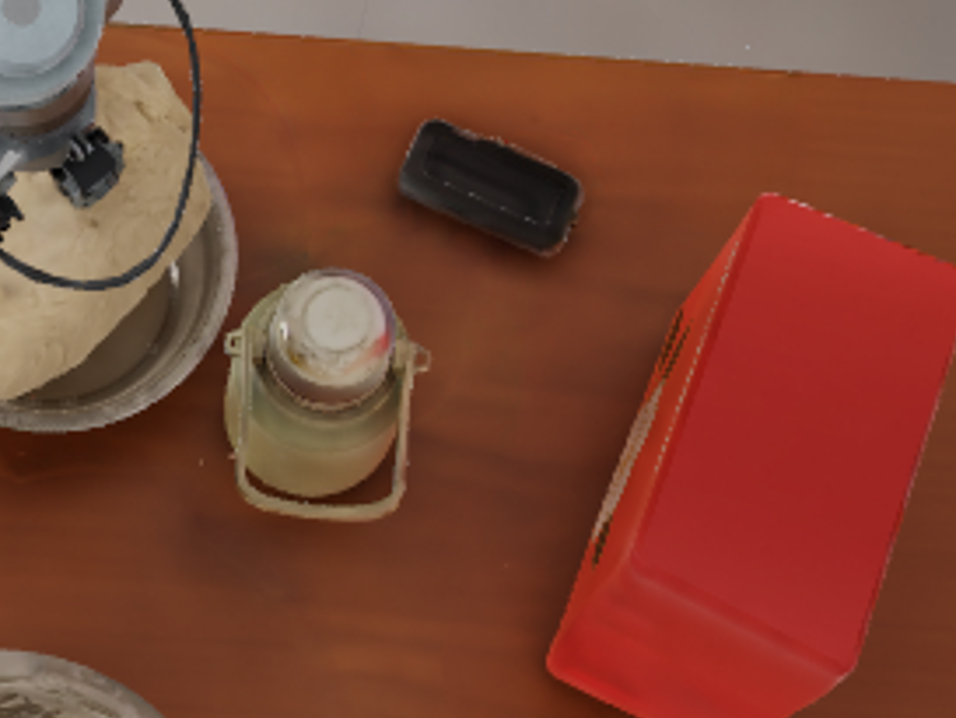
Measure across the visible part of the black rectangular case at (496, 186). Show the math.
Actual size ≈ 11.2 cm
Opposite edges: (410, 149), (577, 222)
Apparent size = √((577 − 410)² + (222 − 149)²) = 182 px
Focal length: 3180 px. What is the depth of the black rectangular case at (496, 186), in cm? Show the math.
Depth = focal length × actual size ÷ apparent size = 3180 × 11.2 ÷ 182 = 195.7 cm
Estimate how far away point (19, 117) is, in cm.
160.3
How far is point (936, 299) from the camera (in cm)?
171.8
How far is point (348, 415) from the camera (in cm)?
179.3
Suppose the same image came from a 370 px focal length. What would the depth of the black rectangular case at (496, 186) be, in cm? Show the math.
Depth = focal length × actual size ÷ apparent size = 370 × 11.2 ÷ 182 = 22.8 cm
